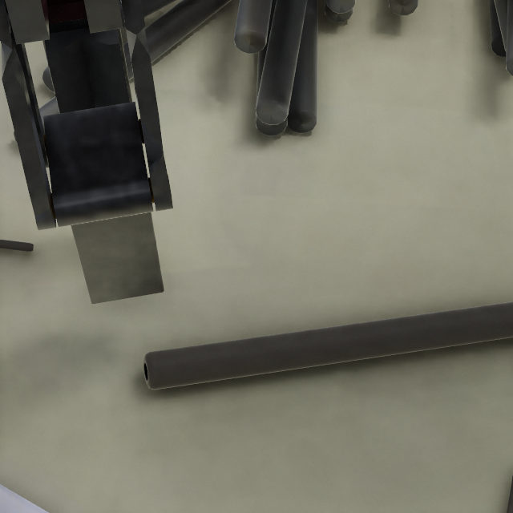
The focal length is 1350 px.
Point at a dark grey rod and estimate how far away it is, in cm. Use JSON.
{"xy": [466, 329], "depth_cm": 40.5}
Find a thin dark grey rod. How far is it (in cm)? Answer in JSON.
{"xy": [26, 246], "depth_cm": 41.6}
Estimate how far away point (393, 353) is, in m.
0.402
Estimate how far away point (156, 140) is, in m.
0.298
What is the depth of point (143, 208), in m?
0.308
